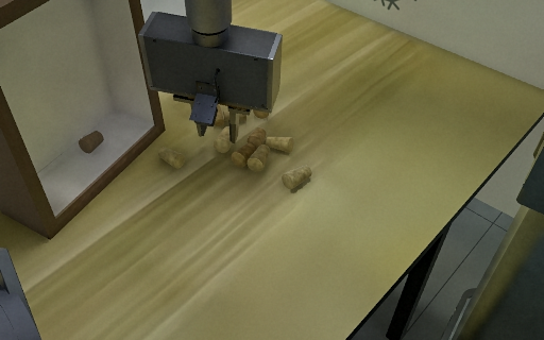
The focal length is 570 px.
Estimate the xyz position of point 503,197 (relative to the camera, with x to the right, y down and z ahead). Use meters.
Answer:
(0.446, 0.052, 1.100)

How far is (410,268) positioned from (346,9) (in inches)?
22.50

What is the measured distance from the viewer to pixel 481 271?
1561mm

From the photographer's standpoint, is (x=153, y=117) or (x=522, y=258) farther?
(x=153, y=117)

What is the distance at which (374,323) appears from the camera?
143.1 centimetres

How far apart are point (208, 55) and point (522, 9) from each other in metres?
0.515

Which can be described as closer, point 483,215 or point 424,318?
point 424,318

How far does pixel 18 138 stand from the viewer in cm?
56.2

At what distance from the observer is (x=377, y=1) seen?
100.7cm

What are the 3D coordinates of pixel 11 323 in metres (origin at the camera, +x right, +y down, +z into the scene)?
(-0.127, 0.074, 0.276)

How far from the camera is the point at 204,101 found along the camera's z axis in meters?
0.658

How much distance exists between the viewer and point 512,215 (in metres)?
1.112

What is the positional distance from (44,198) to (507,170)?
0.810 m

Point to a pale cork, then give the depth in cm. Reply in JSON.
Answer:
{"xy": [283, 143], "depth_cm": 76.4}

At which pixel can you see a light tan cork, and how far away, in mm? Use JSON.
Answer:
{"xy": [225, 142], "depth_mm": 756}

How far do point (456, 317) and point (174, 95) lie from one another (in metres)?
0.407

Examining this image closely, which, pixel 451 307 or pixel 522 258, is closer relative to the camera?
pixel 522 258

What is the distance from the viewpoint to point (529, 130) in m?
0.853

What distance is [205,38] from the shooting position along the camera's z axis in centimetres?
59.8
